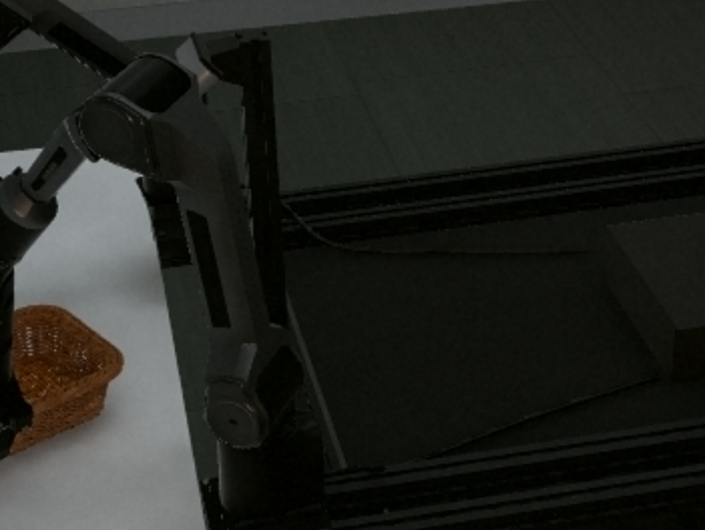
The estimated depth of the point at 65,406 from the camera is 1.9 m.
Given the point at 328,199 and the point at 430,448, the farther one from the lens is the point at 328,199.
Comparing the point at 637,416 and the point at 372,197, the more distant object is the point at 372,197.
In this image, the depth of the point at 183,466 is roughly 1.9 m.
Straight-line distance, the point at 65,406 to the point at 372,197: 0.5 m.
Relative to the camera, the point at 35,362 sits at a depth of 2.1 m.
